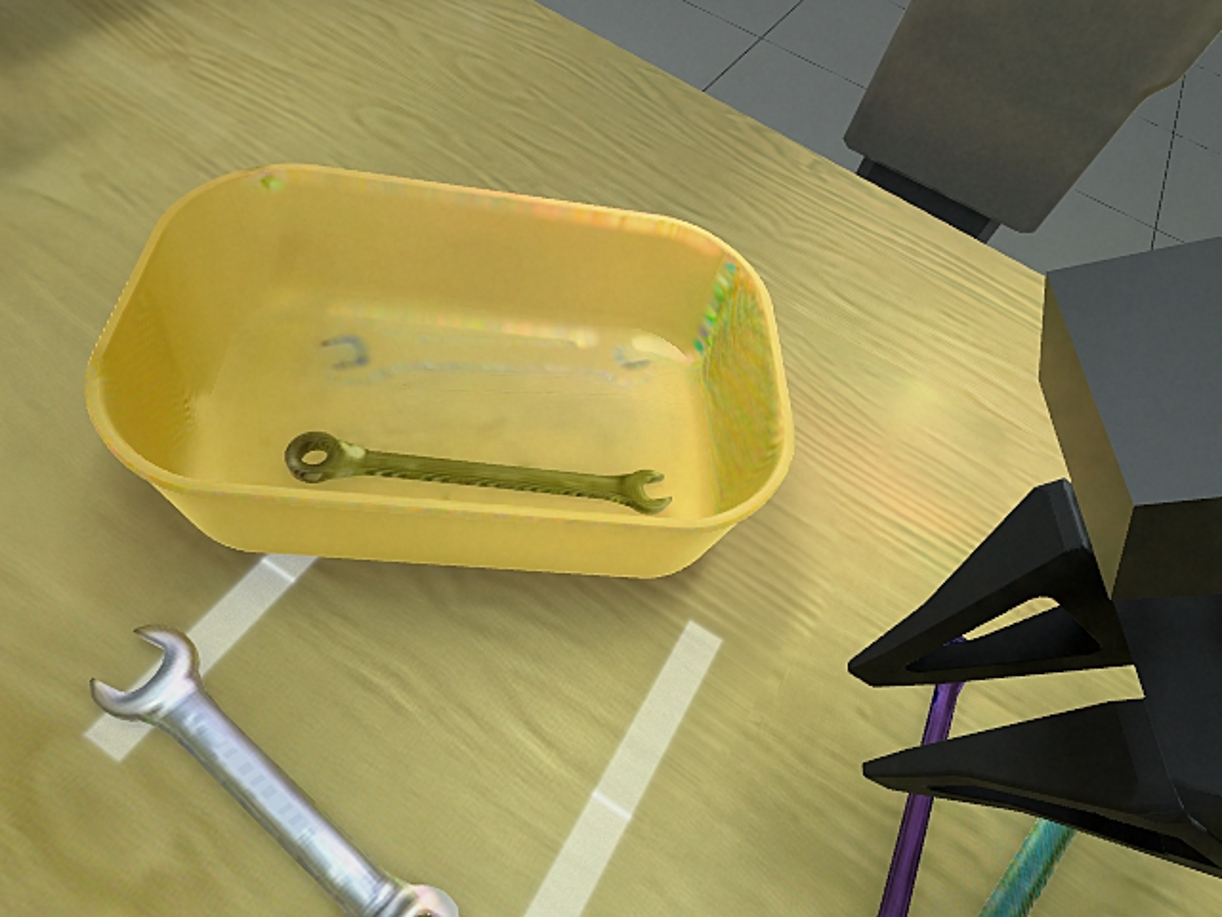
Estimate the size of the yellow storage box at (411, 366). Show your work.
Real span ~ 25.5 cm
Opposite edges: (95, 345), (788, 392)
Apparent span = sqrt((788 - 95)**2 + (392 - 345)**2) = 695 px
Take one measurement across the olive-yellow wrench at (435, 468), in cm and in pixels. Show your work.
Real span ~ 15.3 cm
Opposite edges: (284, 454), (642, 488)
Apparent span = sqrt((642 - 284)**2 + (488 - 454)**2) = 360 px
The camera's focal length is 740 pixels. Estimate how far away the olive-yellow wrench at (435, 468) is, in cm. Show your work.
Depth = focal length * real span / apparent span = 740 * 15.3 / 360 = 31.4 cm
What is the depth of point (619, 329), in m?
0.383
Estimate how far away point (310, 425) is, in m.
0.323
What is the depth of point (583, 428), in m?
0.349
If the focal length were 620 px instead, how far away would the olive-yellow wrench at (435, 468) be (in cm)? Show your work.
Depth = focal length * real span / apparent span = 620 * 15.3 / 360 = 26.4 cm
